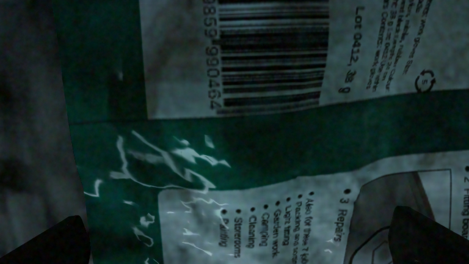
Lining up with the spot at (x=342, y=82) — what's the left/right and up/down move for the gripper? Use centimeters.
2.8 centimetres right; 4.2 centimetres up
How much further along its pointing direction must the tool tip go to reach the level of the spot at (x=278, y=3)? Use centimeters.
0.8 centimetres
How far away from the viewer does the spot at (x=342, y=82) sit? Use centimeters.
9.3 centimetres
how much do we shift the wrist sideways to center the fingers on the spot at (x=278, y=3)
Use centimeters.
0.9 centimetres right
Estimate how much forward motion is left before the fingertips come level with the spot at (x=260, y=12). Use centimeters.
0.7 centimetres
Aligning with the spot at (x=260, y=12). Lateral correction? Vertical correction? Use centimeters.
0.5 centimetres right; 6.0 centimetres up
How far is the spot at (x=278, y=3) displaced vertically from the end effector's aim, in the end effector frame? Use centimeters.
6.2 centimetres up
